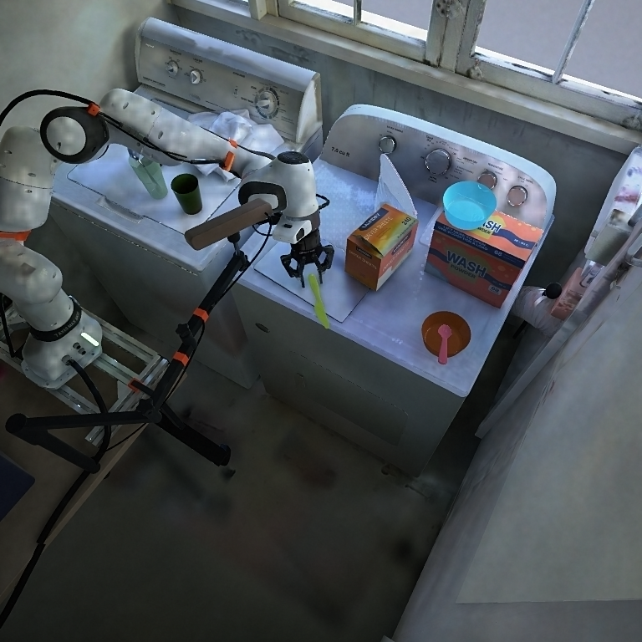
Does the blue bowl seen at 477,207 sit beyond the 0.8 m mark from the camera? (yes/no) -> Yes
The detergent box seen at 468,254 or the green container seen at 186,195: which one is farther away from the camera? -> green container
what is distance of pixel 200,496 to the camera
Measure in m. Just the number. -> 1.98
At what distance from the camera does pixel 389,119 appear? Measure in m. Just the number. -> 1.44
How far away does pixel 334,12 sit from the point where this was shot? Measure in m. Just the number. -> 1.60
